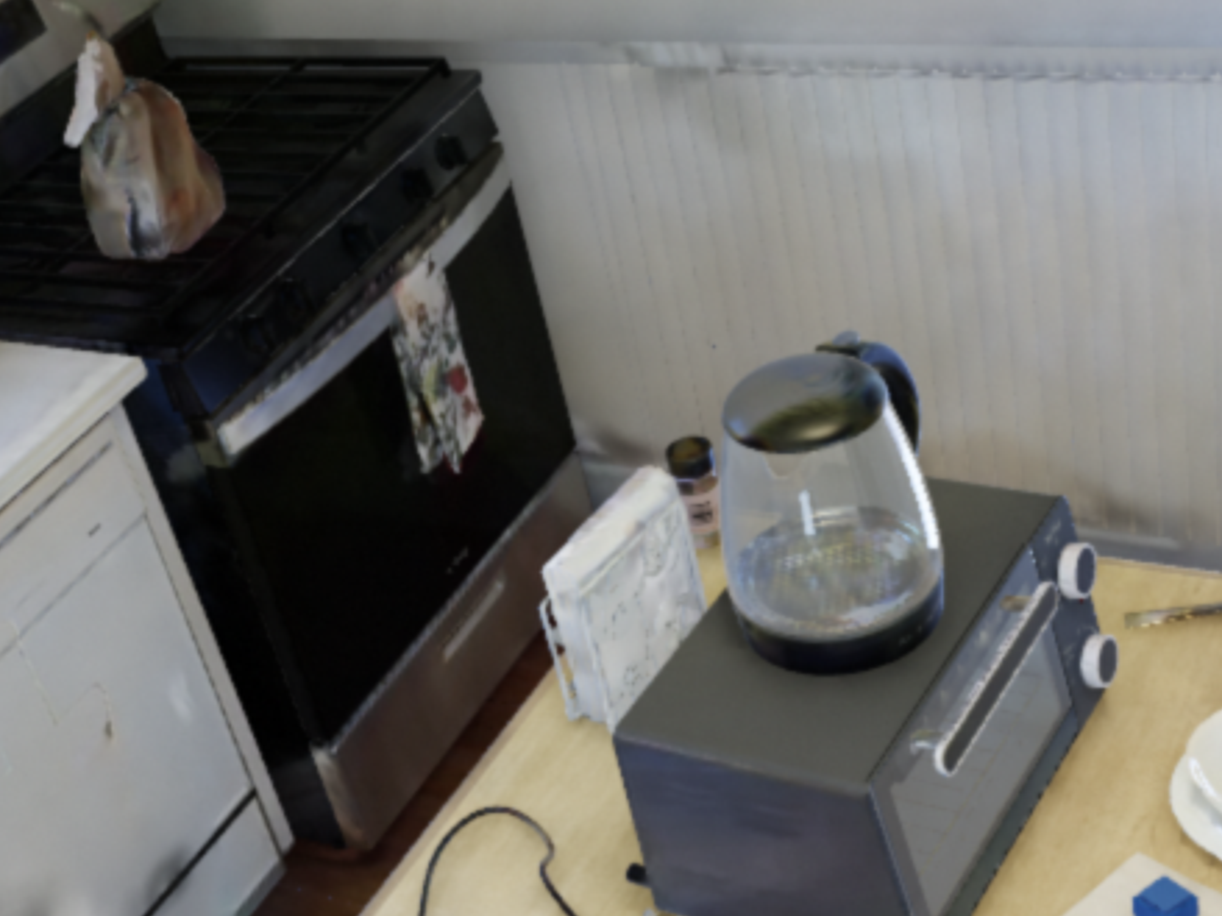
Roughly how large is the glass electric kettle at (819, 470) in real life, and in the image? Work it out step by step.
Physical size ≈ 22.9 cm
Opposite edges: (801, 353), (850, 673)
Apparent size = sqrt((850 - 801)^2 + (673 - 353)^2) = 324 px
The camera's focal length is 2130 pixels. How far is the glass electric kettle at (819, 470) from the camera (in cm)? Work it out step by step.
Distance = focal length * physical size / apparent size = 2130 * 22.9 / 324 = 150.5 cm
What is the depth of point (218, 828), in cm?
296.4
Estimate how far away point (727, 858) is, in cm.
155.3
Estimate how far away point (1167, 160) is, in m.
2.698
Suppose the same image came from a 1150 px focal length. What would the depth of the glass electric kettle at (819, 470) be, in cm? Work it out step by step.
Distance = focal length * physical size / apparent size = 1150 * 22.9 / 324 = 81.3 cm
